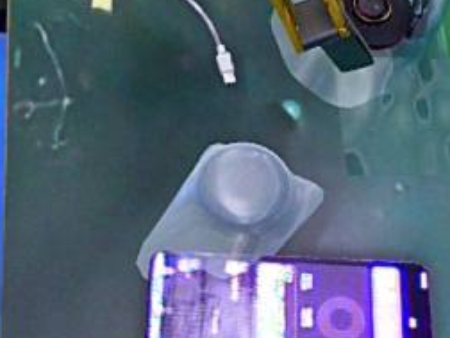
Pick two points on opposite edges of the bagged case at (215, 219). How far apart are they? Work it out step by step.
True span ≈ 6.5 cm
Opposite edges: (178, 192), (263, 255)
Apparent span = √((263 - 178)² + (255 - 192)²) = 106 px
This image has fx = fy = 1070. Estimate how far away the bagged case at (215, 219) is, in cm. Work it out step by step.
Depth = focal length × true span / apparent span = 1070 × 6.5 / 106 = 65.6 cm
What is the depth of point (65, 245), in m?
0.629
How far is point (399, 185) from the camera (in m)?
0.679
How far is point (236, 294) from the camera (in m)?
0.620
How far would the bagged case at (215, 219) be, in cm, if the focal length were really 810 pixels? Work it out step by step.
Depth = focal length × true span / apparent span = 810 × 6.5 / 106 = 49.7 cm
